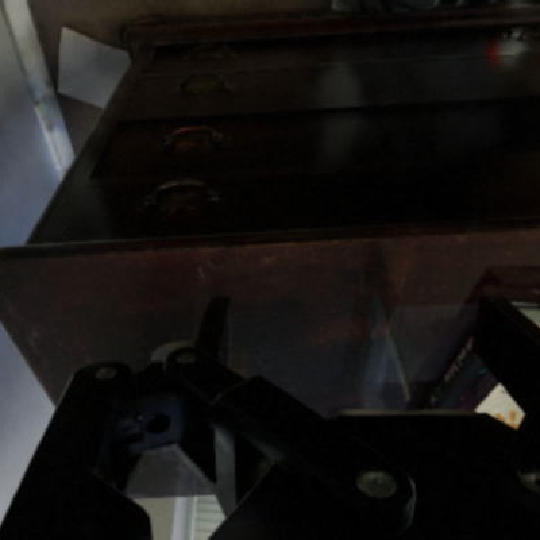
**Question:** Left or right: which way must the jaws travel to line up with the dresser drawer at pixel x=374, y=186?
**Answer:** Right.

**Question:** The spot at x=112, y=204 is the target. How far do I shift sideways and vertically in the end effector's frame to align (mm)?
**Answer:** Left: 185 mm and down: 27 mm.

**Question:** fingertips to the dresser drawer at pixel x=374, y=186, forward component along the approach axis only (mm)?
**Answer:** ~301 mm.

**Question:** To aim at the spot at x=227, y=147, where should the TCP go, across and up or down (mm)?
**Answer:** Left: 78 mm and up: 16 mm.

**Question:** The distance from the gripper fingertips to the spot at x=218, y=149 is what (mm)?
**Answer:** ~418 mm.

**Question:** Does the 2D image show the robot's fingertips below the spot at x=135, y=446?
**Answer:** No.

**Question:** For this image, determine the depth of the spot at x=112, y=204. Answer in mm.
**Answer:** ~456 mm.

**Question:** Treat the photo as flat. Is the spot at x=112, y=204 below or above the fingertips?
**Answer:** Above.

